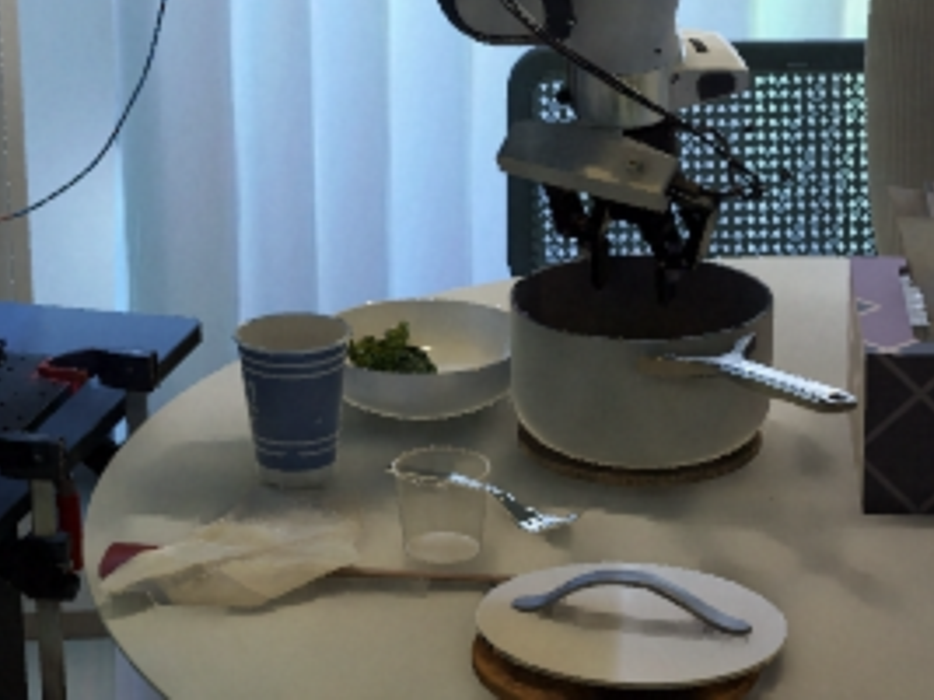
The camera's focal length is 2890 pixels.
- Give your best guess for how wide the clear plastic cup at pixel (439, 474) is. Answer in a sentence.
- The real width of the clear plastic cup at pixel (439, 474) is roughly 0.2 ft.
